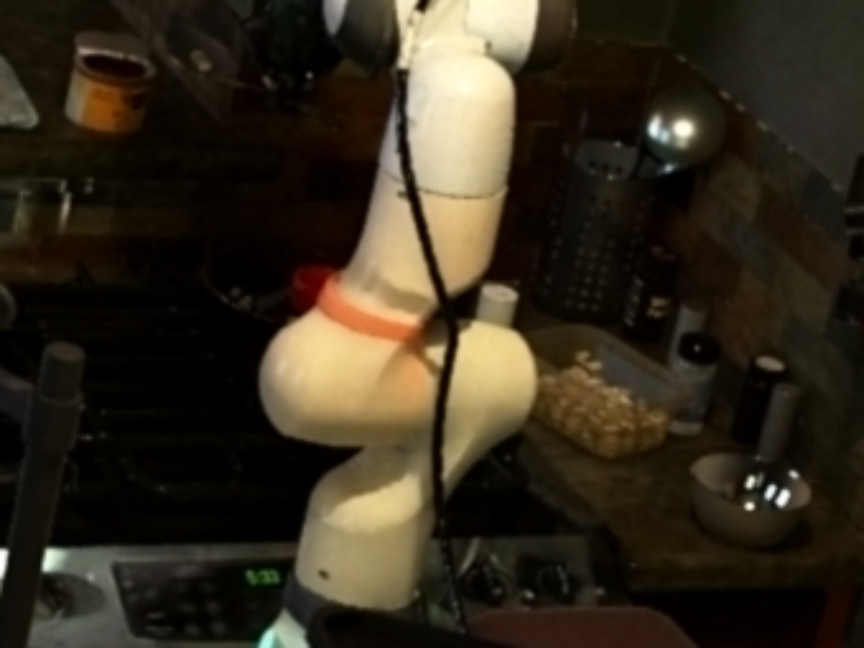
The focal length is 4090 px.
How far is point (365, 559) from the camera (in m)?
3.568
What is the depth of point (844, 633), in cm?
421.6
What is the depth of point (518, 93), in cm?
447.6
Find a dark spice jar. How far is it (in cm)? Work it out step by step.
Location: (640, 309)
Endpoints: (639, 341), (655, 275)
Size in the image = √((655 - 639)² + (341 - 275)²) = 68 px
Real size ≈ 7.8 cm
Distance = focal length × real size / size in the image = 4090 × 7.8 / 68 = 469.1 cm
